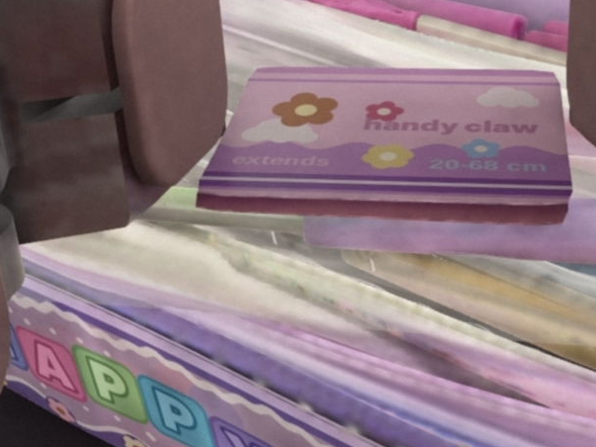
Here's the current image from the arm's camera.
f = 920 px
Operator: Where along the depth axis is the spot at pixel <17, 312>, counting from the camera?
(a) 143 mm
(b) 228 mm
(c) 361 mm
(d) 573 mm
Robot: (b)
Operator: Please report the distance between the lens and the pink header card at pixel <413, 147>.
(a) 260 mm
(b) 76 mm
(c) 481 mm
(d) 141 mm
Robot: (d)
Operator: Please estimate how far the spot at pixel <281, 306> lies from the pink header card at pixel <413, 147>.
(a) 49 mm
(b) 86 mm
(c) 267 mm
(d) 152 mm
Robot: (a)
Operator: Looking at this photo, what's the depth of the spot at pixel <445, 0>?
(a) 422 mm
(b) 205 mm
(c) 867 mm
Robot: (a)
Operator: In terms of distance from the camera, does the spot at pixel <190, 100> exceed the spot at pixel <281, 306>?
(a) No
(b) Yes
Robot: (a)
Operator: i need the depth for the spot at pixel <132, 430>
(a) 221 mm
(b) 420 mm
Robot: (a)
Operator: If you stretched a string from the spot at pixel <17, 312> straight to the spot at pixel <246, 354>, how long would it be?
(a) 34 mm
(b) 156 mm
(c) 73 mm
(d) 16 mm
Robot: (c)
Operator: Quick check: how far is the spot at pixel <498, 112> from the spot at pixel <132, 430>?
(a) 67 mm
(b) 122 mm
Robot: (b)
